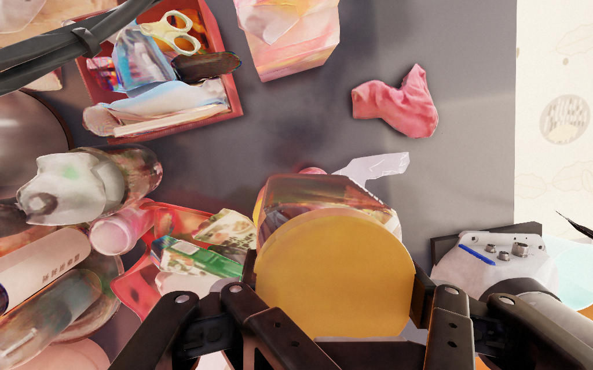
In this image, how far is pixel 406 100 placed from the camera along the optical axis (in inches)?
17.92

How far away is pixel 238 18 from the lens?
10.55 inches

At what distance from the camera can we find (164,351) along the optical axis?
0.263 ft

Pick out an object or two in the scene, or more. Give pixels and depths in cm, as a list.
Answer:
- glass bottle (41, 326): 38.8 cm
- pink cloth (422, 119): 45.7 cm
- sauce bottle (22, 268): 36.6 cm

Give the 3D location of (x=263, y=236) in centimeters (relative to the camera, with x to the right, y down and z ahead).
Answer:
(-1.6, 2.5, 14.0)

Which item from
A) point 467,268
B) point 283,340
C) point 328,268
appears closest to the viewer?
point 283,340

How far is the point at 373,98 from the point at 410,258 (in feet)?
1.254

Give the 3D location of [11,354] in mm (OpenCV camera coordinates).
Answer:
(-352, 210, 354)

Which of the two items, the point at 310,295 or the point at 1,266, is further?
the point at 1,266

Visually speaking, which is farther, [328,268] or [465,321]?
[328,268]

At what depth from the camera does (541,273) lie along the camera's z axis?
451 mm

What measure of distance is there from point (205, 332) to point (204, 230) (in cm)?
34.1

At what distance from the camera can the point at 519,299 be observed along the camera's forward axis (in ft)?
0.366

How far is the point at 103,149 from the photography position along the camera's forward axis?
0.360 meters

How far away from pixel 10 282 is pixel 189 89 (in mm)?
318

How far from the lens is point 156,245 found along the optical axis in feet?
1.357

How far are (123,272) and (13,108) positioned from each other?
0.924ft

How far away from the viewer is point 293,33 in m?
0.313
